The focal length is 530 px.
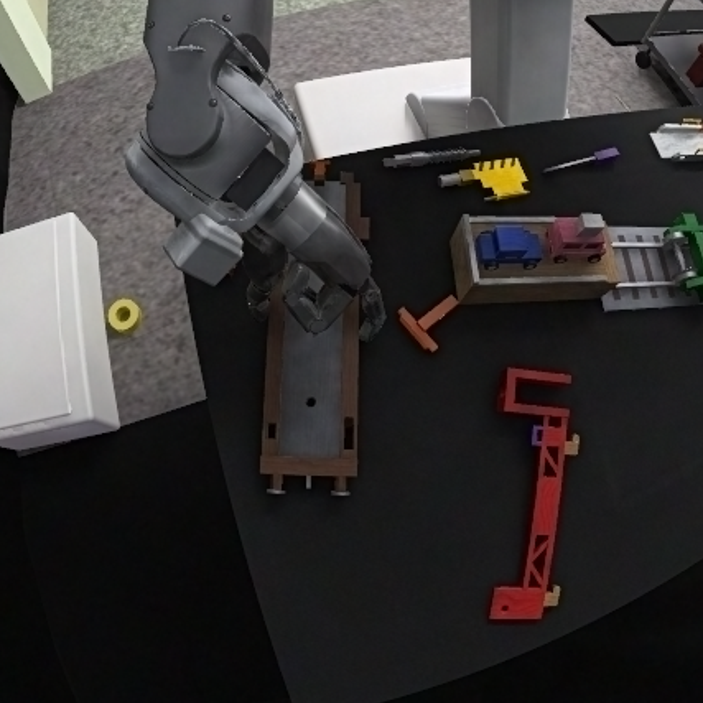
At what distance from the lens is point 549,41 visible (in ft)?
2.304

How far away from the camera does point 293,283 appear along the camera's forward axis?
1.277 ft

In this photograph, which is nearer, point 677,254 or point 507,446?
point 507,446

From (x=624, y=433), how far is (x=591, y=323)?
0.132 m

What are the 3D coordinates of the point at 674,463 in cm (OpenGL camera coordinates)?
(37.2, -13.9, -52.5)

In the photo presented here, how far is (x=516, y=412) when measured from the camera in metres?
0.507

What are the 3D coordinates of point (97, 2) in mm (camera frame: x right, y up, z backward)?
(-974, 1298, -1519)

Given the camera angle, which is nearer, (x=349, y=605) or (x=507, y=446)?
(x=349, y=605)

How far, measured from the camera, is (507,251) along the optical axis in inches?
18.96

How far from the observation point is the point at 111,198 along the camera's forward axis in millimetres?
1305

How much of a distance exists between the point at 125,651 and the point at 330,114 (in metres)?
1.340

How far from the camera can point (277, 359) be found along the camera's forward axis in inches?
20.08

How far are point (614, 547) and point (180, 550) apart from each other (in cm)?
91.8

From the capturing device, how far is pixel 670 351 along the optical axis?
1.837ft

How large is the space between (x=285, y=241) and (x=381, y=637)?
1.259 feet

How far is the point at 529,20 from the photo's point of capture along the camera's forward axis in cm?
66.7

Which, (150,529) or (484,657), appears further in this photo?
(150,529)
